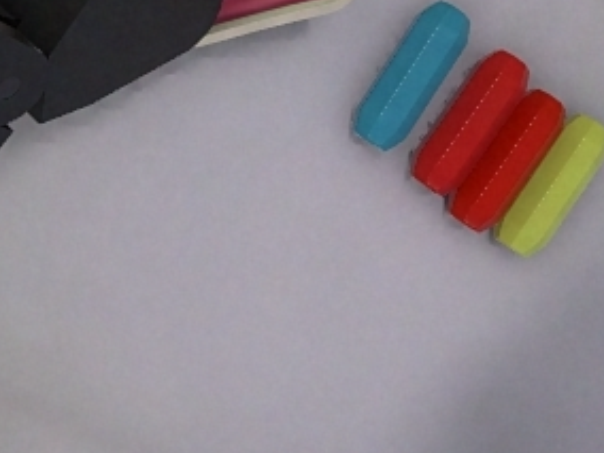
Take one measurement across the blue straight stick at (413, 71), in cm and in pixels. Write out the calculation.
True size ≈ 5.1 cm
Endpoints: (368, 142), (455, 8)
Apparent size = sqrt((455 - 368)^2 + (142 - 8)^2) = 160 px
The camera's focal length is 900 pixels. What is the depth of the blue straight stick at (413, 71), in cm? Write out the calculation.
Depth = focal length * true size / apparent size = 900 * 5.1 / 160 = 28.7 cm
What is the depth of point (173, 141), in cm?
29.7
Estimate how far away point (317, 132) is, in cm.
30.4
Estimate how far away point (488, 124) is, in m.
0.293
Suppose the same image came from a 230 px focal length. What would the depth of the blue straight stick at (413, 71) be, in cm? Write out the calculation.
Depth = focal length * true size / apparent size = 230 * 5.1 / 160 = 7.3 cm
